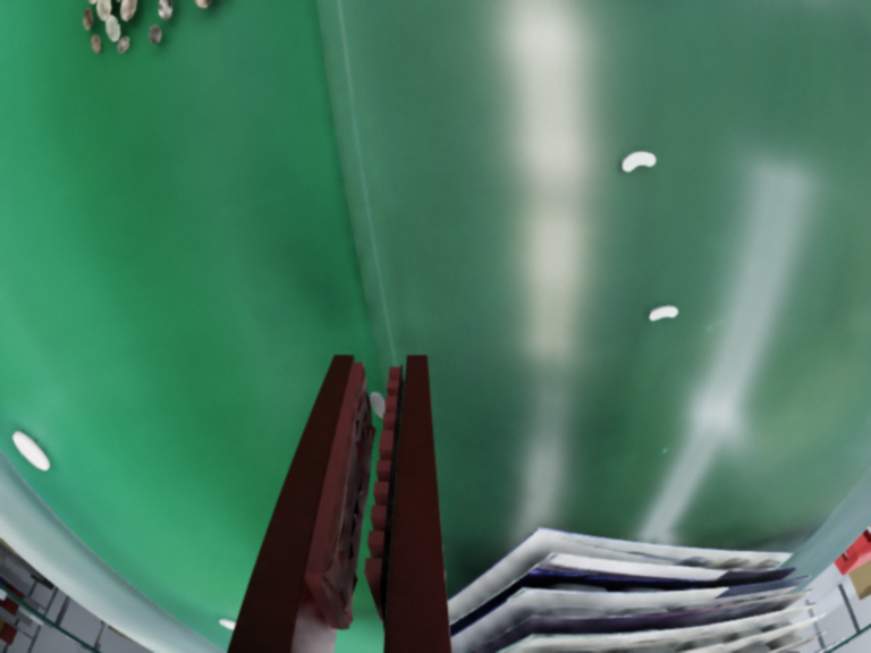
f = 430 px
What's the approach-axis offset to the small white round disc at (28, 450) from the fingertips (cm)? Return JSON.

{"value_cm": 3.0}

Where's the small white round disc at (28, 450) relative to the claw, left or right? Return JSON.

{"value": "left"}

